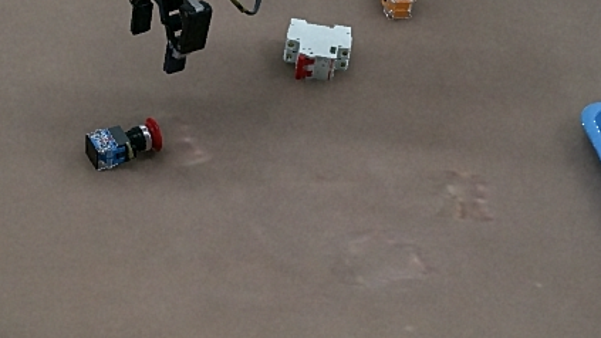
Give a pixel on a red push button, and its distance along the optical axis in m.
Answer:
[100, 142], 2.234 m

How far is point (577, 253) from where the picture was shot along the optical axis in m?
2.25

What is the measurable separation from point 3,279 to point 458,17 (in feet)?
2.42

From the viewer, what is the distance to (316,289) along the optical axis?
7.055ft

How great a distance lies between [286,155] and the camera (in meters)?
2.31

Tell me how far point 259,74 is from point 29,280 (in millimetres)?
444

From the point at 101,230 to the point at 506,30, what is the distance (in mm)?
641

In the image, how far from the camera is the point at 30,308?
81.66 inches

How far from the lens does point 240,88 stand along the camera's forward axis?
2385 mm

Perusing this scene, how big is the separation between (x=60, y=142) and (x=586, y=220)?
0.59m

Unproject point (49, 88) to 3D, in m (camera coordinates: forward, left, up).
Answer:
(2.339, 0.288, 0.092)

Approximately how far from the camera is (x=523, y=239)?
7.391ft

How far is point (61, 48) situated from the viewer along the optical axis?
94.34 inches

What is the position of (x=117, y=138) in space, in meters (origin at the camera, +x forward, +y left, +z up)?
(2.241, 0.201, 0.033)

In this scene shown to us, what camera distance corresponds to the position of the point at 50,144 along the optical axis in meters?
2.27
